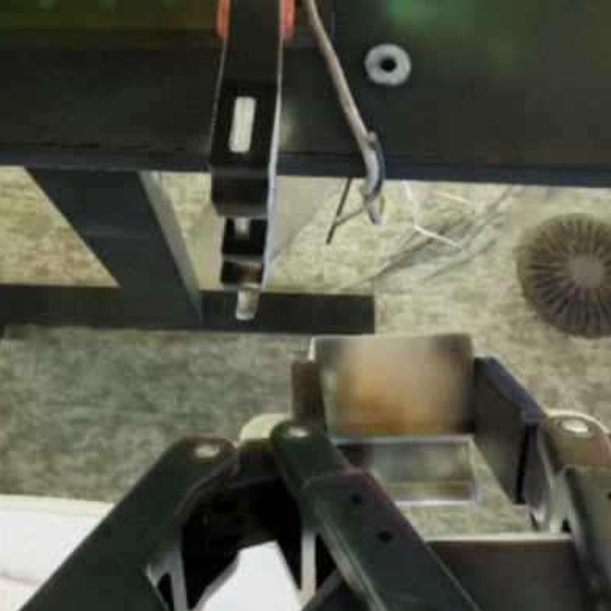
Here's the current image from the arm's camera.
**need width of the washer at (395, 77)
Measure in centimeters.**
1.9 cm

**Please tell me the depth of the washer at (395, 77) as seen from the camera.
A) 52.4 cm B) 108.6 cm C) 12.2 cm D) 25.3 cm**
D

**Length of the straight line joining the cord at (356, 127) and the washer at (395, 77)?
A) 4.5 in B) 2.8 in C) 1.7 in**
C

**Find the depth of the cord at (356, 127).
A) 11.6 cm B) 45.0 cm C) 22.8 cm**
C

